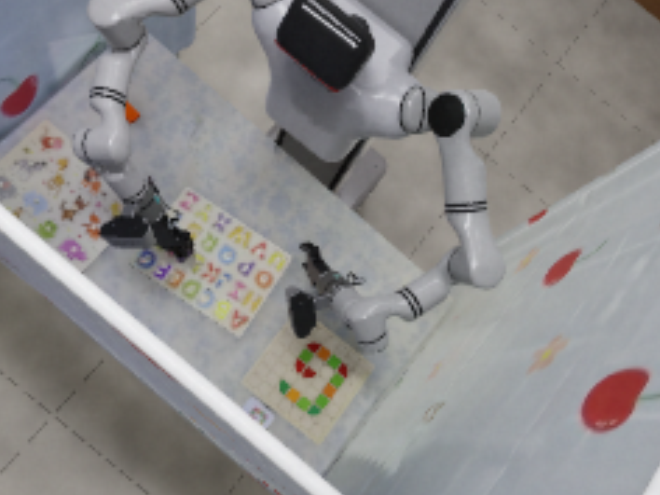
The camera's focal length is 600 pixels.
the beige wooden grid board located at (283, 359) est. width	0.7 feet.
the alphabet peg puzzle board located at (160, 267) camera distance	4.4 feet.
